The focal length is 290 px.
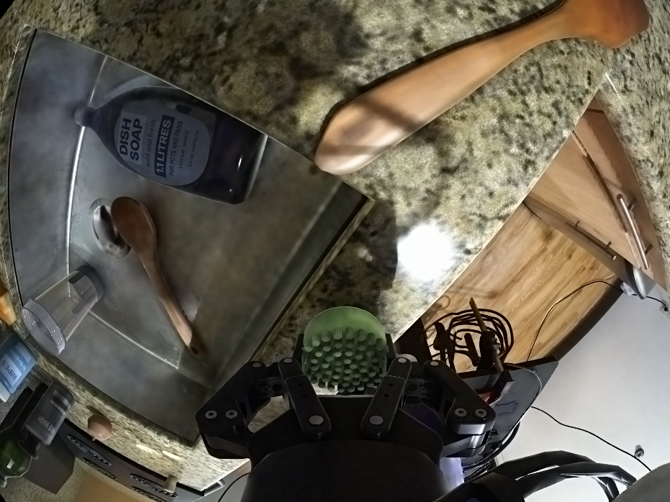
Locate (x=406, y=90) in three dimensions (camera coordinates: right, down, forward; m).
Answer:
(0.039, -0.088, 0.137)

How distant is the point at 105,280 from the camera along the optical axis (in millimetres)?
406

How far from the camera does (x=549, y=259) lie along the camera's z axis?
113.7 centimetres

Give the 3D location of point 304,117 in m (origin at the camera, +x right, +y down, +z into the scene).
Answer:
(-0.018, -0.078, 0.155)

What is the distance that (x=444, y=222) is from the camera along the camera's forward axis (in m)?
0.18

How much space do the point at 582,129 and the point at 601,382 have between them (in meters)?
1.67

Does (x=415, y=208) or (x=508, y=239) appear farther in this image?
(x=508, y=239)

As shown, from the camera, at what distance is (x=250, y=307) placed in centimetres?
41.3

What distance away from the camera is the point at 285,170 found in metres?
0.32

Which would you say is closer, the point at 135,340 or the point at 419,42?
the point at 419,42

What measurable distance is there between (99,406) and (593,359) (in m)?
2.15

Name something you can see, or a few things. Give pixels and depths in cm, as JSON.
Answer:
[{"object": "blue container", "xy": [34, 362], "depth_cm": 30.5}, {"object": "brown wooden spatula", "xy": [429, 80], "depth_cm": 13.4}, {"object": "green scrub brush", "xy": [332, 349], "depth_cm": 17.7}, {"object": "clear cup", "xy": [55, 311], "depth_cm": 28.5}, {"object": "wooden spoon", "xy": [139, 239], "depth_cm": 35.1}]

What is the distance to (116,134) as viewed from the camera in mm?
240

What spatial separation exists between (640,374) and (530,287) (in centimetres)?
89.7

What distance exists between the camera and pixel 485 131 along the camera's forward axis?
0.15 meters

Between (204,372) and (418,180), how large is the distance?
53.4 cm

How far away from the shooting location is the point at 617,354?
0.98 m

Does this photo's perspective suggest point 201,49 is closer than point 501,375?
Yes
